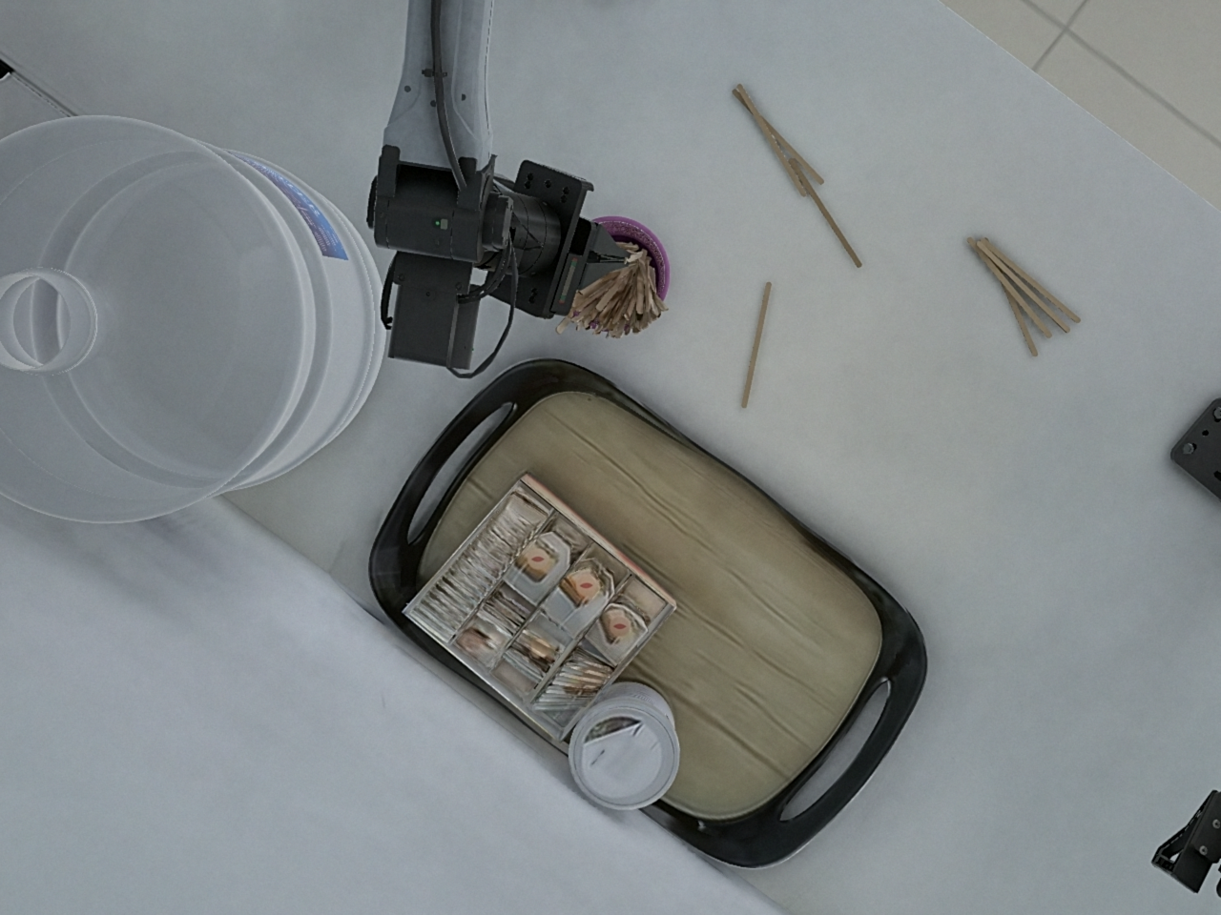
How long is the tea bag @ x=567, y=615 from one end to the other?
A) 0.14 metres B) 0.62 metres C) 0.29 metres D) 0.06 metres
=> D) 0.06 metres
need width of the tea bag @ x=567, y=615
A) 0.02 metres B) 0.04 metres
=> B) 0.04 metres
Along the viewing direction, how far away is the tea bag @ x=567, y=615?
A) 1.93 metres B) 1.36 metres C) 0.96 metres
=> B) 1.36 metres
